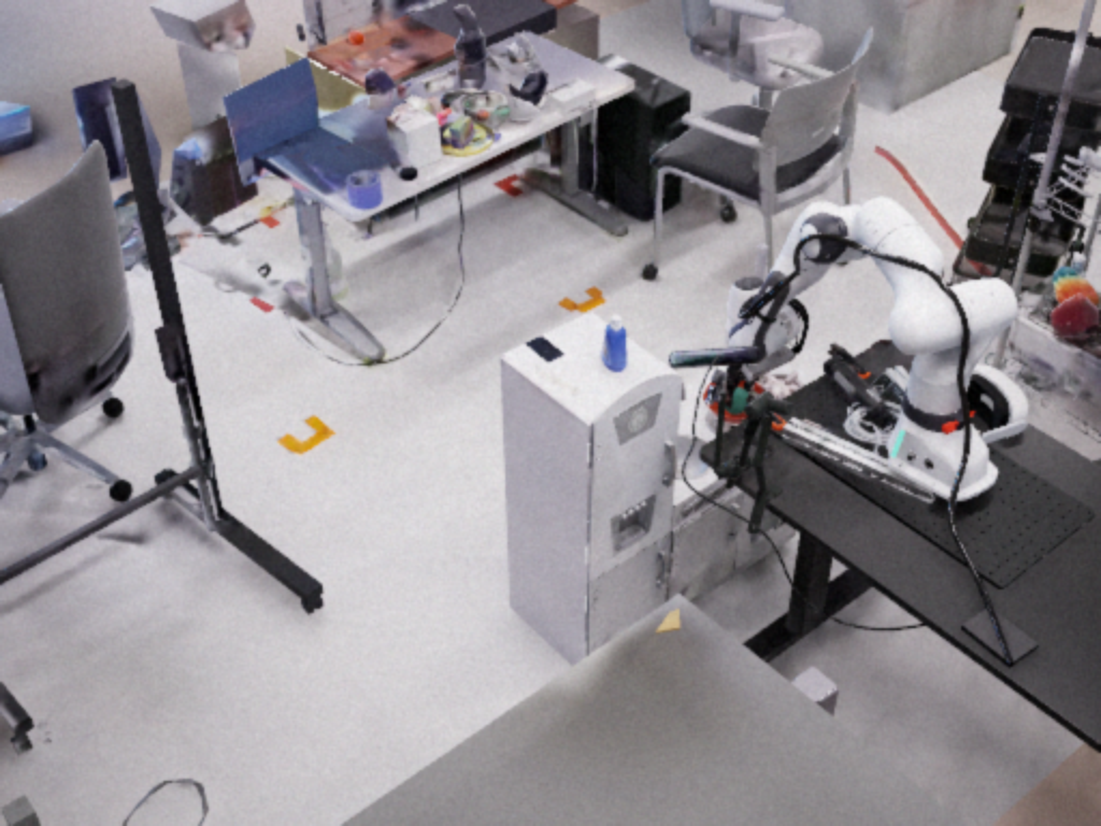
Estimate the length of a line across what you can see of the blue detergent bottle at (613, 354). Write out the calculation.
True size ≈ 9.6 cm
Opposite edges: (613, 329), (613, 372)
Size in the image = 372 - 329 = 43 px
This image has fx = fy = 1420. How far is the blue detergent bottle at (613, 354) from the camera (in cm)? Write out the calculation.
Depth = focal length · true size / size in the image = 1420 · 9.6 / 43 = 317.0 cm
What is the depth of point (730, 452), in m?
2.940
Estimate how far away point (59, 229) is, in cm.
320.1
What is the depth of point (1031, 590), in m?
2.644
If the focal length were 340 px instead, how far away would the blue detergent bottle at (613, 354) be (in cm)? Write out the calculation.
Depth = focal length · true size / size in the image = 340 · 9.6 / 43 = 75.9 cm
